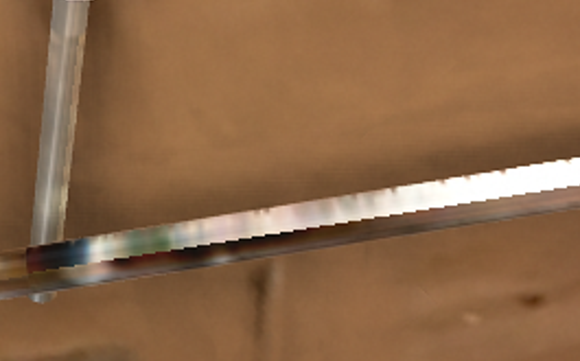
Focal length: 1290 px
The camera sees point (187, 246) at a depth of 122 mm.
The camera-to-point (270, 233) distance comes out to 122 mm.
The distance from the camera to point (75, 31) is 115 mm.
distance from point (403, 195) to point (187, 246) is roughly 21 mm
